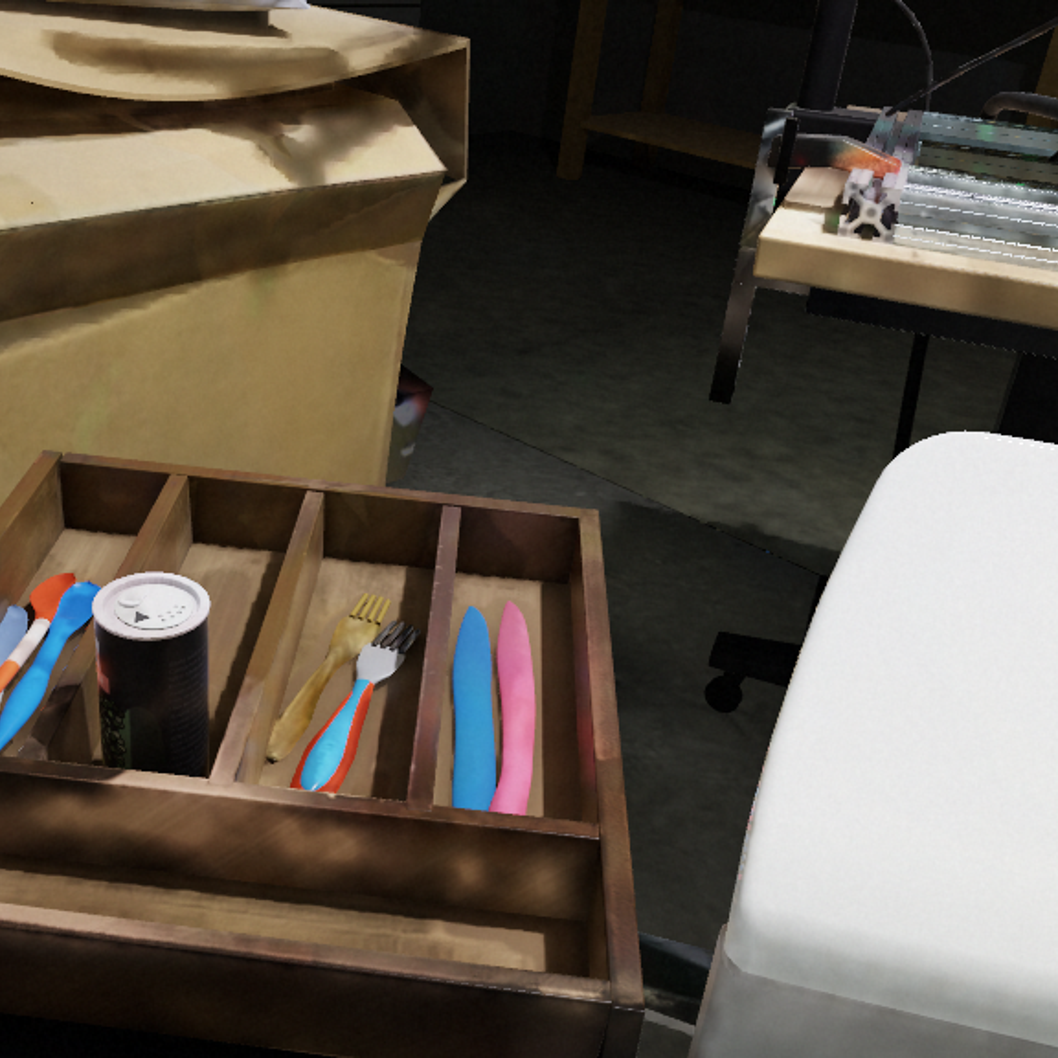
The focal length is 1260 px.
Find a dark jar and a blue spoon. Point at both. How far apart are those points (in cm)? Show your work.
Dark jar: at (140, 700), depth ≈ 45.2 cm
Blue spoon: at (19, 711), depth ≈ 52.0 cm
Offset across the image ≈ 6.5 cm
Depth offset = 52.0 - 45.2 = 6.8 cm
Straight-line distance = √(offset across the image² + depth offset²) = √(6.5² + 6.8²) = 9.4 cm
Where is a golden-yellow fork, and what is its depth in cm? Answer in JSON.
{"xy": [359, 630], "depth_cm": 59.7}
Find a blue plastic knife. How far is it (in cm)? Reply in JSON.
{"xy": [476, 748], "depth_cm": 52.6}
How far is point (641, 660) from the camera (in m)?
1.894
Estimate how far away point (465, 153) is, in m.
1.036
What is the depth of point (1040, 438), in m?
1.449
